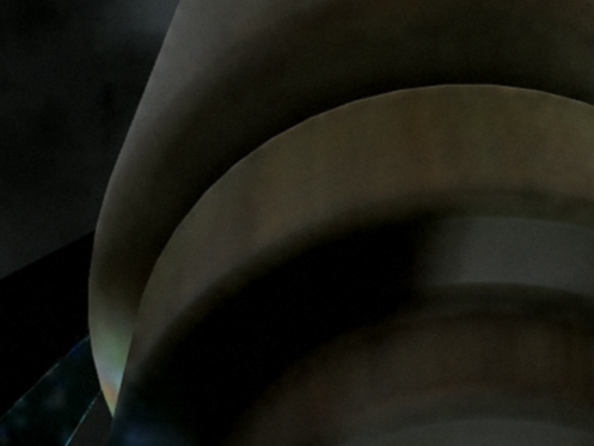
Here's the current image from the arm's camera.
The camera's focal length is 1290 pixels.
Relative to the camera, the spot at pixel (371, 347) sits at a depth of 0.09 metres.
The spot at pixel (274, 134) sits 0.11 metres from the camera.
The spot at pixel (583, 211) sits 0.09 metres from the camera.
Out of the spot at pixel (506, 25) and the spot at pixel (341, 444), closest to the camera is the spot at pixel (341, 444).
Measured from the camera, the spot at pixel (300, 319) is 0.09 metres away.
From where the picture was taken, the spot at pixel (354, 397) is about 0.09 metres away.
